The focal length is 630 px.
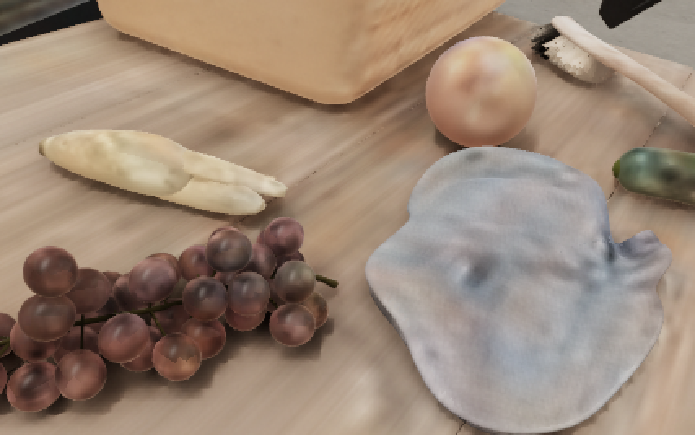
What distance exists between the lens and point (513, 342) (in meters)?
0.27

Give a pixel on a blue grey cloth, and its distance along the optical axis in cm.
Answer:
[498, 326], 27.2 cm

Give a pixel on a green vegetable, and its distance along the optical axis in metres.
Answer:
[690, 176], 0.369 metres

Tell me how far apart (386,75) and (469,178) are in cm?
15.0

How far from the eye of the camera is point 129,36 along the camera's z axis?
528mm

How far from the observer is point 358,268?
312 mm

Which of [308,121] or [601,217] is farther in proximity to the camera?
[308,121]

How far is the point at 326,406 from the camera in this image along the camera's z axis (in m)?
0.24

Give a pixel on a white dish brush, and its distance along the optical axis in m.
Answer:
(563, 33), 0.535 m

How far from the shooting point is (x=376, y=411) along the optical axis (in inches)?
9.60

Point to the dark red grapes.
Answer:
[235,284]

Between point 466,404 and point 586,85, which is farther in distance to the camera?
point 586,85

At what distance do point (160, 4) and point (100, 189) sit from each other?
187 mm

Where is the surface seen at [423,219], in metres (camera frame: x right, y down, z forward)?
(0.040, 0.001, 0.328)

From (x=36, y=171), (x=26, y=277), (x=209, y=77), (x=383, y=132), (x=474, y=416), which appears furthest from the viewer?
(x=209, y=77)

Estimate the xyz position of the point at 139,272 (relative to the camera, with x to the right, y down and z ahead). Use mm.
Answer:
(-79, 21, 238)

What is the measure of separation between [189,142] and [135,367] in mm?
188

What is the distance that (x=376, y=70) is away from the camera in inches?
17.50

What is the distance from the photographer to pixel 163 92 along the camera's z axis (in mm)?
450

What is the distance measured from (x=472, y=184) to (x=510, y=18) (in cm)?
38.8

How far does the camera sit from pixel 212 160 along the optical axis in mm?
331
